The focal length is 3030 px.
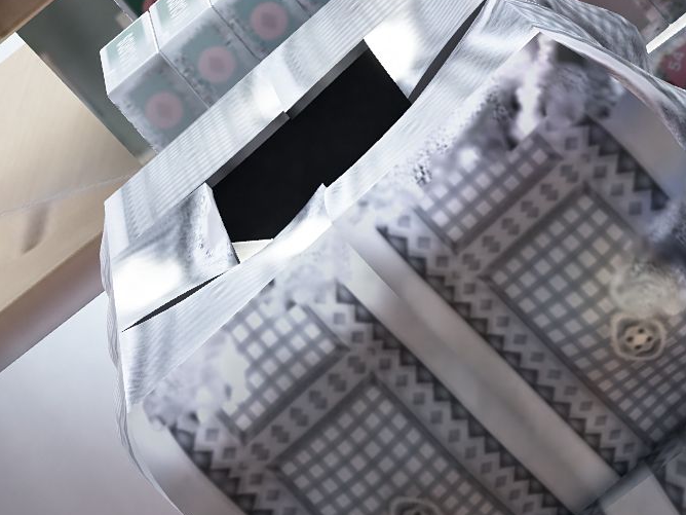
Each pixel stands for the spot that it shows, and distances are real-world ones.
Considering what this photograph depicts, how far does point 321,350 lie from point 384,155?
49 mm

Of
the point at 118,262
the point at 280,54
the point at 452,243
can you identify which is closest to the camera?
the point at 452,243

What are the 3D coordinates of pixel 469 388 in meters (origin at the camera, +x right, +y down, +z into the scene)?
(0.027, 0.027, 0.637)

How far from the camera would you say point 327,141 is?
0.807 meters

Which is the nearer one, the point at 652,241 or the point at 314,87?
the point at 652,241

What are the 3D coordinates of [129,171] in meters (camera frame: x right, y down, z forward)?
(-0.112, -0.045, 1.598)

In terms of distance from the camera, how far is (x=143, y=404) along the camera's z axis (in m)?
0.634

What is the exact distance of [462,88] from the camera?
64.6 centimetres

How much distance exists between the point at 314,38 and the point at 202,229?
0.074 m

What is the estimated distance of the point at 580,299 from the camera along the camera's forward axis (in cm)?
62.6

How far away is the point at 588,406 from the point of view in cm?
64.1

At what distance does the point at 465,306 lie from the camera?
2.070 ft

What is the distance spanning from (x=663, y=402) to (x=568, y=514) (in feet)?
0.104

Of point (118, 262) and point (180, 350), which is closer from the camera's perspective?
point (180, 350)

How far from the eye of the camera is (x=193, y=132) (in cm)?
79.5

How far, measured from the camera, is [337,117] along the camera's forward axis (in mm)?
806

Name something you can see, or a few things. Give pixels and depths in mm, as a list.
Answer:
- grey card box (421, 257): 624 mm

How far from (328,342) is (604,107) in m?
0.075
